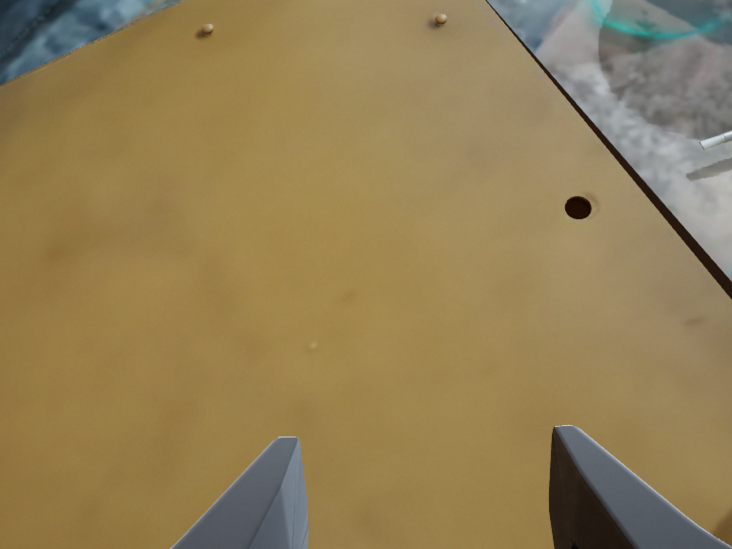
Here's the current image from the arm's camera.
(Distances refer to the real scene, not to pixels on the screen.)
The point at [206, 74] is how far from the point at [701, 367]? 18.5 cm
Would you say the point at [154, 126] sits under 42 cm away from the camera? Yes
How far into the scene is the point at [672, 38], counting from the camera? 32.8 cm
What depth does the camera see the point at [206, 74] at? 30.6 cm
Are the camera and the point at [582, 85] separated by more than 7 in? Yes
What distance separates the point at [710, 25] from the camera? 32.9 cm
